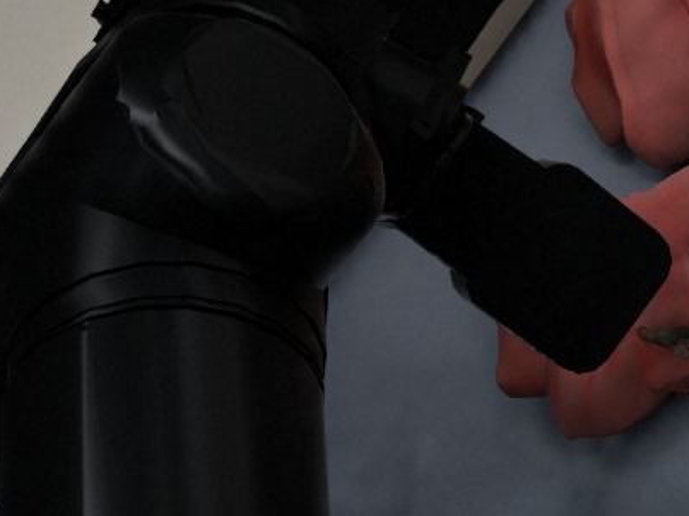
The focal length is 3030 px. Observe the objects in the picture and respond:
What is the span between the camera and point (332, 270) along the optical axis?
2.325 feet

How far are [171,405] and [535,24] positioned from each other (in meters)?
0.56

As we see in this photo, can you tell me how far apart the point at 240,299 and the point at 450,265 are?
7.53 inches

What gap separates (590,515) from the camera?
107.8cm

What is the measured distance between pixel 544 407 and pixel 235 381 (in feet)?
1.49

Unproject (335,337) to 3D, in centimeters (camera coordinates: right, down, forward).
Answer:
(-0.3, 3.1, 117.6)

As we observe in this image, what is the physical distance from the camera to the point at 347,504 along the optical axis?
113.8cm

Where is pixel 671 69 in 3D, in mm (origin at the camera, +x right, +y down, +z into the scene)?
(118, -68, 1098)

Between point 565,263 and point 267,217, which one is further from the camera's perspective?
point 565,263

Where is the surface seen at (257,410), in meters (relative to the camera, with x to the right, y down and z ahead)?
(-0.019, 0.034, 0.664)

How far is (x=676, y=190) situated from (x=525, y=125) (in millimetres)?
122

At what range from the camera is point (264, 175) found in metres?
0.68

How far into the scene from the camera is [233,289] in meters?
0.68

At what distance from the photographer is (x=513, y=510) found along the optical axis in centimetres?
109.6

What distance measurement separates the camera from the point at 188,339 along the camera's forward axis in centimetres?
66.9

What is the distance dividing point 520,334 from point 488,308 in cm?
1.2

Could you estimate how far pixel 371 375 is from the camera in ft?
3.80

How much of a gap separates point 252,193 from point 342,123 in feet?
0.14

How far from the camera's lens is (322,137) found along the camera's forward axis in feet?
2.31
